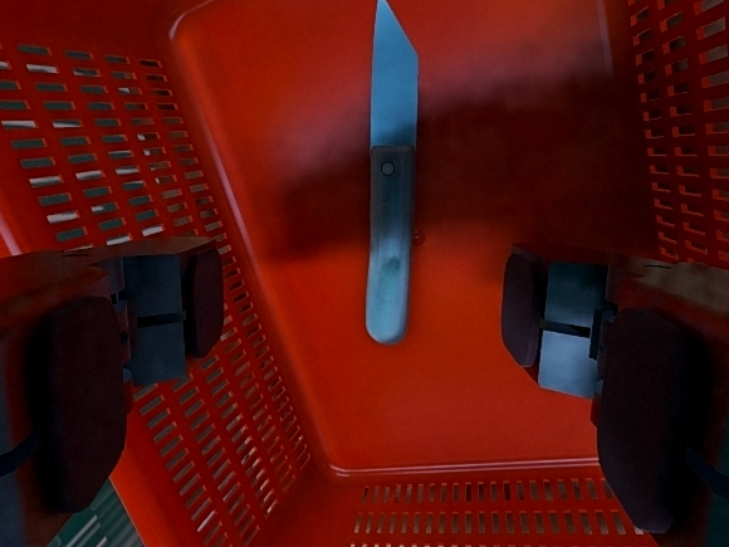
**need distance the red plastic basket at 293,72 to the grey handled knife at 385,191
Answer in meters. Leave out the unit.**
0.071

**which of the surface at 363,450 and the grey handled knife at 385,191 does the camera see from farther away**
surface at 363,450

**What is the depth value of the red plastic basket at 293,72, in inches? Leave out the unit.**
8.2

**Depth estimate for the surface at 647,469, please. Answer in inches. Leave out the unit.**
2.4

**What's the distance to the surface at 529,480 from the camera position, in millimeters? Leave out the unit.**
237

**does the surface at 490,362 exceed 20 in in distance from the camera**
no

